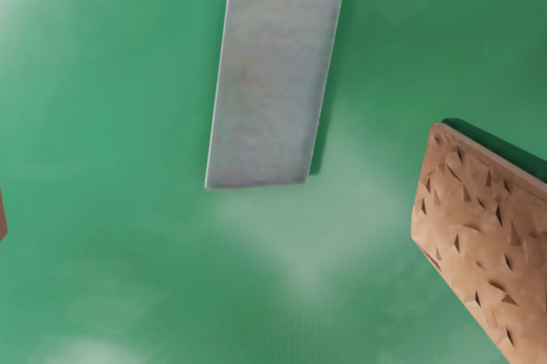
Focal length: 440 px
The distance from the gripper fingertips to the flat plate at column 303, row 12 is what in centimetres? Roughly 6.4 centimeters
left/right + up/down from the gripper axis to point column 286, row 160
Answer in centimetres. Right by 2.6 centimeters and down by 1.9 centimeters
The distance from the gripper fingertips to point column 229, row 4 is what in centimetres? Roughly 6.0 centimeters
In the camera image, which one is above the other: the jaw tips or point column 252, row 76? Point column 252, row 76
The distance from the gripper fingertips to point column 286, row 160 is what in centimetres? Roughly 6.6 centimeters
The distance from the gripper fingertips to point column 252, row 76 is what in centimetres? Roughly 5.6 centimeters
